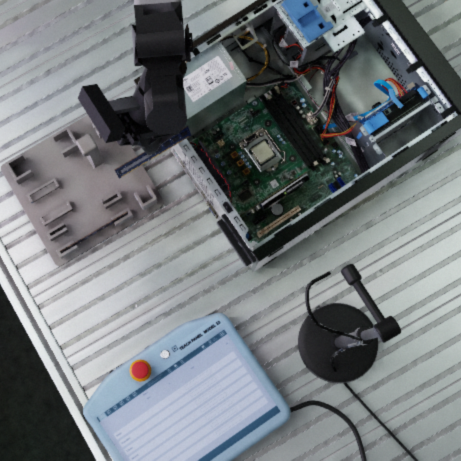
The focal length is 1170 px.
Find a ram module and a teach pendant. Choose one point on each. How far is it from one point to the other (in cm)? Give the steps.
Ram module: pixel (172, 141), depth ≈ 183.2 cm
Teach pendant: pixel (177, 418), depth ≈ 193.6 cm
Difference across the image ≈ 45.7 cm
Depth difference = 193.6 - 183.2 = 10.4 cm
Straight-line distance = √(difference across the image² + depth difference²) = √(45.7² + 10.4²) = 46.9 cm
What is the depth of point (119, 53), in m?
2.098
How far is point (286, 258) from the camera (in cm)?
201.8
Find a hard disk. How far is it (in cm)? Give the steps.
Location: (394, 115)
Opposite edges: (367, 130), (425, 91)
Apparent span = √((425 - 367)² + (130 - 91)²) = 70 px
Physical span ≈ 11.6 cm
Depth = focal length × physical span / apparent span = 1170 × 11.6 / 70 = 193.9 cm
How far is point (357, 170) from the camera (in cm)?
202.7
